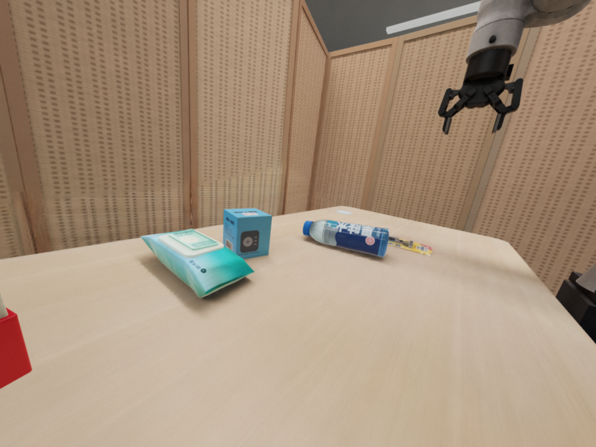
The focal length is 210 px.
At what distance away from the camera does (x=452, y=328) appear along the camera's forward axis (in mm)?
273

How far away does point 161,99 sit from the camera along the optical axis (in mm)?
867

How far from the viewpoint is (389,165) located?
1378mm

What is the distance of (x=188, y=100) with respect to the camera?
923 mm

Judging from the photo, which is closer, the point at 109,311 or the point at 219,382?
the point at 219,382

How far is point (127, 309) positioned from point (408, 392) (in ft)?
0.987

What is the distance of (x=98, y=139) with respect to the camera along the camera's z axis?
30.46 inches

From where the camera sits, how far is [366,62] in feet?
4.512

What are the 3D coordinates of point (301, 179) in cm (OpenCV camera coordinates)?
(2.5, -31.9, 152.1)

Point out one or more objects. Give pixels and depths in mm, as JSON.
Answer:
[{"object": "yellow blister pack", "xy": [416, 248], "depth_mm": 578}, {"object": "small blue box", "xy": [245, 223], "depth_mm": 378}]

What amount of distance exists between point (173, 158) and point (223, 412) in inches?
40.89

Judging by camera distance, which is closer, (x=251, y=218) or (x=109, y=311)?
(x=109, y=311)

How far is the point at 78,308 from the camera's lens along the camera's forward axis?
23.4 cm

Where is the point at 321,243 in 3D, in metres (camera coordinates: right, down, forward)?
(0.060, 0.051, 0.536)

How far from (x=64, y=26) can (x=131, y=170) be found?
17.77 inches

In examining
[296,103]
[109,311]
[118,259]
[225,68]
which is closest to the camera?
[109,311]

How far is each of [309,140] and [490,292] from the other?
1375 mm

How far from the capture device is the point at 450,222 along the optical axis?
120.2 cm
